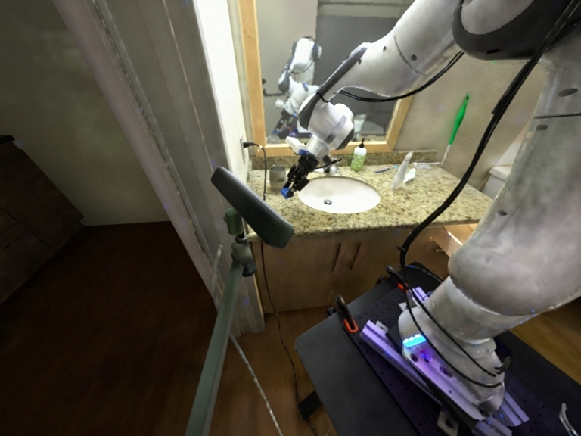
Is the surface at (x=299, y=221) or the surface at (x=164, y=50) the nearer one?
surface at (x=164, y=50)
Find the distance between the green soap pump bottle at (x=361, y=152) and the surface at (x=544, y=260). Answer in cm.
95.1
Please determine how far apart the surface at (x=337, y=299) and the surface at (x=343, y=385) are. Answer in cm.
20.7
